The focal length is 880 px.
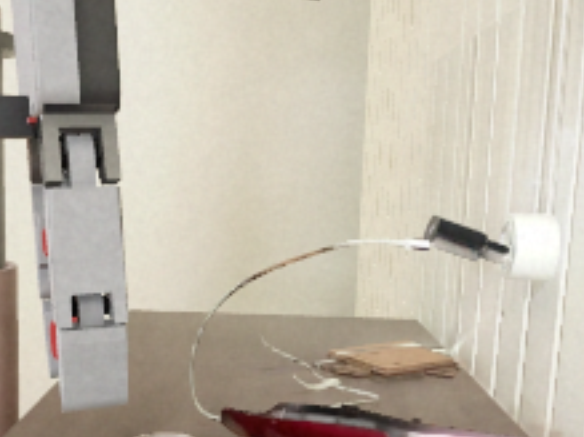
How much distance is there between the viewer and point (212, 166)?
7.027 ft

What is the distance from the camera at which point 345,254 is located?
7.088 feet

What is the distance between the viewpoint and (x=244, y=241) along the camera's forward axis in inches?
84.78

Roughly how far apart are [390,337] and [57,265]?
2.295 ft

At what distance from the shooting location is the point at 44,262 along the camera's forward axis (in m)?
0.55

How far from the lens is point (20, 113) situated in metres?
0.49

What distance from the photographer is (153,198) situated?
2143mm

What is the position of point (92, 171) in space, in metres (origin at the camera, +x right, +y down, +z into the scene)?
(-0.102, -0.023, 0.459)

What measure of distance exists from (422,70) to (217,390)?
0.70m

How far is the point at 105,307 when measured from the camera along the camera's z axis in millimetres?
472

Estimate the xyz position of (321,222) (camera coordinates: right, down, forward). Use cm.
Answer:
(7.3, 1.3, 215.5)

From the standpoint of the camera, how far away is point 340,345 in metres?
1.03

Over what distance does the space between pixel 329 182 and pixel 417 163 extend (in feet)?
2.67

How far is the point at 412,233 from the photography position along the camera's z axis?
135.9cm

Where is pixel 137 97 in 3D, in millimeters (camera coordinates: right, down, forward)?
(-362, -279, 2129)
